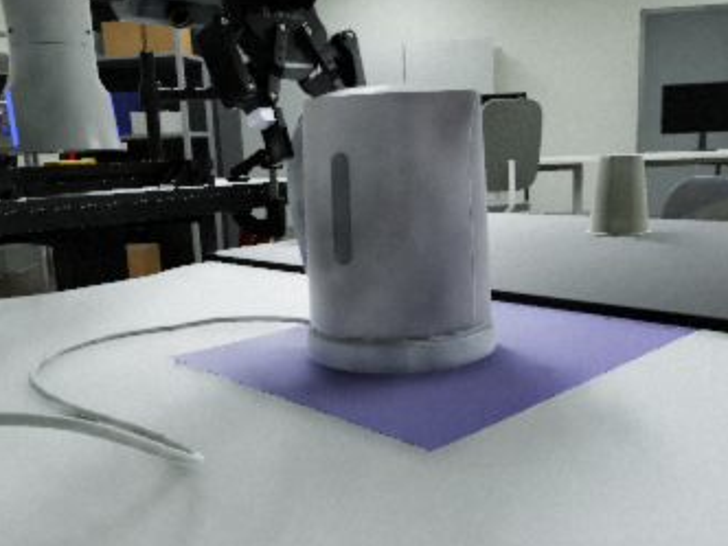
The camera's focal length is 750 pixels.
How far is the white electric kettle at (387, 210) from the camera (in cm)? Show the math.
Real span ≈ 16.0 cm
Endpoints: (381, 85), (395, 341)
Span in the image = √((395 − 381)² + (341 − 85)²) = 256 px
Distance = focal length × real span / span in the image = 750 × 16.0 / 256 = 46.9 cm
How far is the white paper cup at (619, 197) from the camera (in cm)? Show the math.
Real span ≈ 10.7 cm
Endpoints: (619, 156), (619, 236)
Span in the image = 236 − 156 = 80 px
Distance = focal length × real span / span in the image = 750 × 10.7 / 80 = 100.3 cm
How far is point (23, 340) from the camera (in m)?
0.63
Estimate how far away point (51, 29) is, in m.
0.99
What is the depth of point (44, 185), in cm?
98.5
